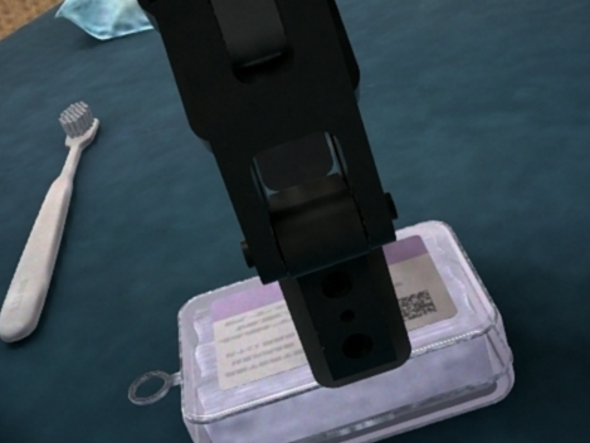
Q1. Depth of the toothbrush at [81, 126] from the viewer? Measure in mm.
A1. About 474 mm.

Q2. Along the viewing direction, how far away is point [217, 76]? Measure in mm.
A2. About 143 mm.

Q3. i need the depth for point [1, 28]
Measure in mm.
A3. About 1078 mm.

Q4. Check whether the distance from the camera to point [34, 292] is below 150 mm. Yes or no?
A4. No.

Q5. Distance between point [495, 22] and the toothbrush at [81, 126] please
Measure in mm.
A5. About 212 mm.

Q6. Depth of point [410, 271] from the viewer? Measure in mm.
A6. About 261 mm.

